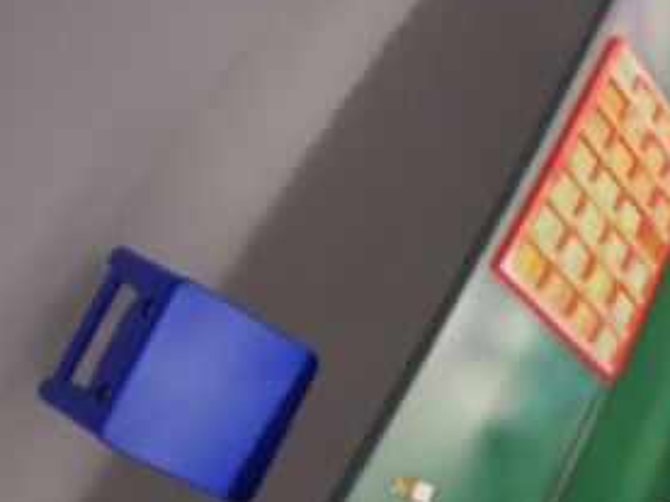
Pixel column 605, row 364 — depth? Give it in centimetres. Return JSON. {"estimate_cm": 112.3}
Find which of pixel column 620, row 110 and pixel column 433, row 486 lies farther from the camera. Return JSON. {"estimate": "pixel column 620, row 110"}
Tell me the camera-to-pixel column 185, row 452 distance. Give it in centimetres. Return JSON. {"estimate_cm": 107.3}
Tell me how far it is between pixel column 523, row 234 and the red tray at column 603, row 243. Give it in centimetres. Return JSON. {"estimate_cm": 19.2}
